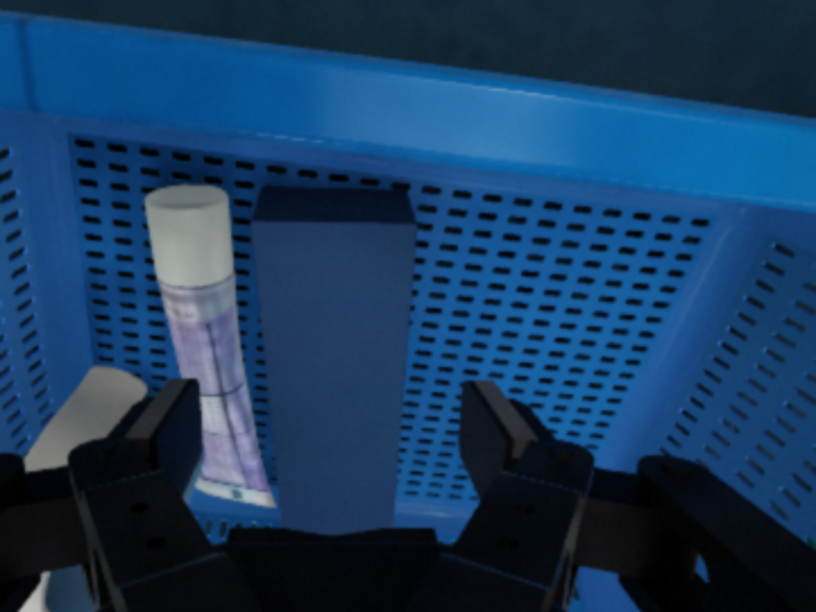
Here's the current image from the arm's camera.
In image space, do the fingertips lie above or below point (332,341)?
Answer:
below
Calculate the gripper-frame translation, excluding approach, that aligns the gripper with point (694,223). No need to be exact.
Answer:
15 centimetres right, then 4 centimetres up
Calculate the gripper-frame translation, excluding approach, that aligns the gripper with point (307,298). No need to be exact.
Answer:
1 centimetre left, then 2 centimetres up
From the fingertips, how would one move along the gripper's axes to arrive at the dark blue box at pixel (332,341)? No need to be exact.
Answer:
0 centimetres right, then 0 centimetres up, then 7 centimetres forward
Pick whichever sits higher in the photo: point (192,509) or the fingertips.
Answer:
the fingertips
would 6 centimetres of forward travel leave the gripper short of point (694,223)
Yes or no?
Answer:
yes
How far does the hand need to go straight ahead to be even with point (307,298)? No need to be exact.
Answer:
6 centimetres
